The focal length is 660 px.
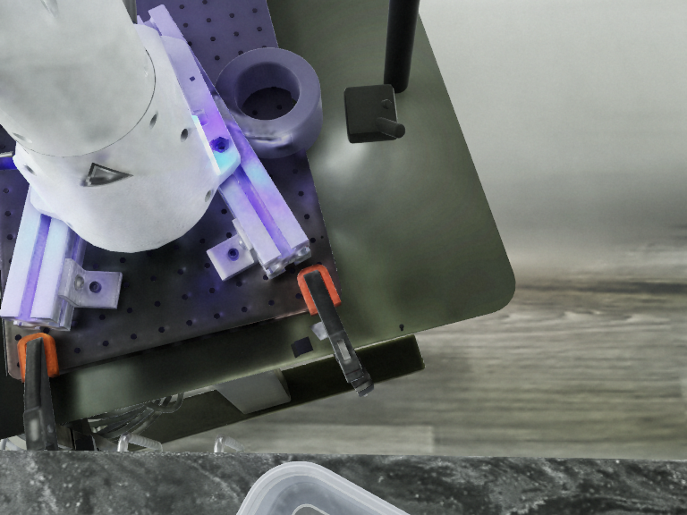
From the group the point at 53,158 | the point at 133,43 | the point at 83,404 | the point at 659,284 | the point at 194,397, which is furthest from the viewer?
the point at 659,284

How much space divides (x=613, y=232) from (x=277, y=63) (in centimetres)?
101.0

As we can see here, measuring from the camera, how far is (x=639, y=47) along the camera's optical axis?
158.2cm

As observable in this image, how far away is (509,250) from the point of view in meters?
1.412

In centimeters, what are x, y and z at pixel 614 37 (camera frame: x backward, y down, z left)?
(-159.4, -52.7, -64.9)

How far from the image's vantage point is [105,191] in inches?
19.59

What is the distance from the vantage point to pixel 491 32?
1610 millimetres

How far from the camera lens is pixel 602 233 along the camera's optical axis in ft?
4.657

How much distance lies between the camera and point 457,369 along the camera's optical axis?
1.327 metres

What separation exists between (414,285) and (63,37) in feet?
1.216

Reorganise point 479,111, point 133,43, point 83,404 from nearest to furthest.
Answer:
point 133,43
point 83,404
point 479,111

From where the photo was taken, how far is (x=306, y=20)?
73.4cm

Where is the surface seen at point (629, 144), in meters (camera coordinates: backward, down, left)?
(-1.492, -0.254, -0.642)

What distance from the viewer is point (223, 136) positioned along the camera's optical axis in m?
0.602

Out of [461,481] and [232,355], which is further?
[232,355]

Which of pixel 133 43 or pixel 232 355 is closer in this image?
pixel 133 43

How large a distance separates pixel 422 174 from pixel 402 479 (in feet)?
1.063

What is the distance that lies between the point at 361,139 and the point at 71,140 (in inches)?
11.59

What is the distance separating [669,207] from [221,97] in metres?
1.146

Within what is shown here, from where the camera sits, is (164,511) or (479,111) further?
(479,111)

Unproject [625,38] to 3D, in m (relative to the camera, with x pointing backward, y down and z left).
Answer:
(-1.592, -0.524, -0.676)

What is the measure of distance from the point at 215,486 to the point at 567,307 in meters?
1.071

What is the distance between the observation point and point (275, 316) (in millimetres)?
605
